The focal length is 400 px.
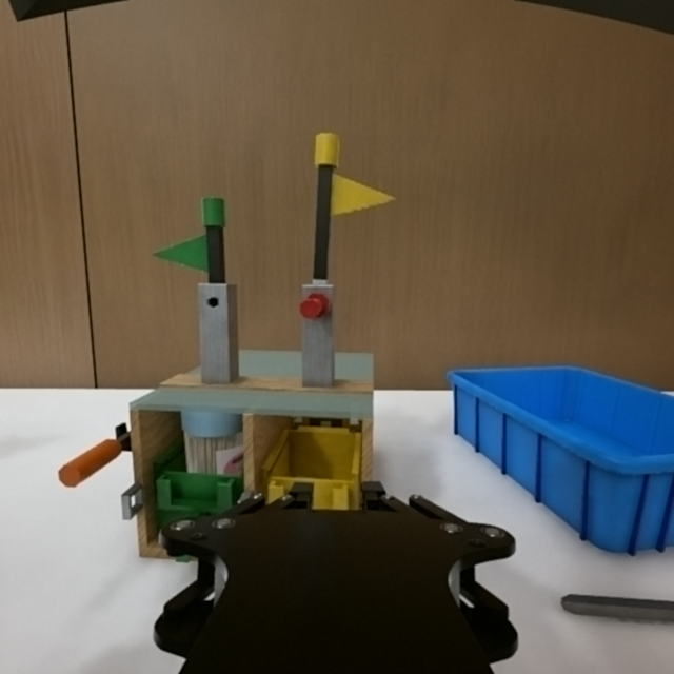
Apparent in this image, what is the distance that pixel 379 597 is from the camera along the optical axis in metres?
0.07

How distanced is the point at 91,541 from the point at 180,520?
22.3cm

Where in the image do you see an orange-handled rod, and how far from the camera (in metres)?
(94, 464), 0.213 metres

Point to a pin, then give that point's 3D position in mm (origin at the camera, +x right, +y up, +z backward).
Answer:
(315, 303), at (-12, 19, -228)

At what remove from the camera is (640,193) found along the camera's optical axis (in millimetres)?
604

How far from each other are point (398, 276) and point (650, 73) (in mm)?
460

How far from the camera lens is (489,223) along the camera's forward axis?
1.987 feet

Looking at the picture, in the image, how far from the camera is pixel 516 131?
587mm

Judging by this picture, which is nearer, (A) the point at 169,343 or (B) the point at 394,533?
(B) the point at 394,533

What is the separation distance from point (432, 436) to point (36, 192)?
25.53 inches

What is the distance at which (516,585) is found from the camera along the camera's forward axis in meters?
0.24

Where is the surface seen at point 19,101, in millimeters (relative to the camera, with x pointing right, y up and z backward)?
(-448, 332, -567)

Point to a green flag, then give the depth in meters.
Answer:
[195,250], 0.271 meters

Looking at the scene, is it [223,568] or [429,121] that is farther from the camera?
[429,121]

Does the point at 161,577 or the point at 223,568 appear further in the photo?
the point at 161,577

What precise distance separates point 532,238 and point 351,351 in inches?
12.79

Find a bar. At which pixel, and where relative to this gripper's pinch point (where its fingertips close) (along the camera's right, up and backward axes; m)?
(650, 612), offset (0.164, -0.074, -0.038)

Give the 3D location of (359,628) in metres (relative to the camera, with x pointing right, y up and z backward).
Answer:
(0.004, -0.045, -0.062)

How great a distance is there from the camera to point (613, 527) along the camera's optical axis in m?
0.26

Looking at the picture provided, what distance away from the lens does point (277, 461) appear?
10.79 inches

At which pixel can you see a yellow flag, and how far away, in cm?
[330,195], 25.6 cm

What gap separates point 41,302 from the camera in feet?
2.00

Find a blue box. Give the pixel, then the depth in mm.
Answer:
(593, 468), 264 mm
